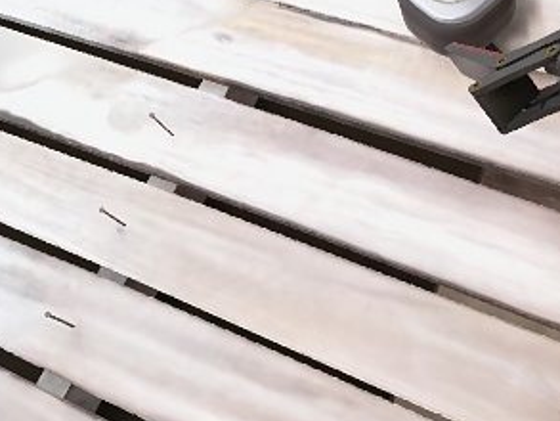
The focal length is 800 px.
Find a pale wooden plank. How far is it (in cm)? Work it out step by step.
Location: (476, 374)
Edges: (358, 378), (397, 279)
Span in pixels = sqrt((397 - 358)^2 + (378 - 279)^2) = 106 px
Real span: about 6.6 cm
Distance = focal length * real span / span in pixels = 800 * 6.6 / 106 = 49.8 cm
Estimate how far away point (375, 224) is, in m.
0.548
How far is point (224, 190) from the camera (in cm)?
58.0
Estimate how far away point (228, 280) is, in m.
0.548
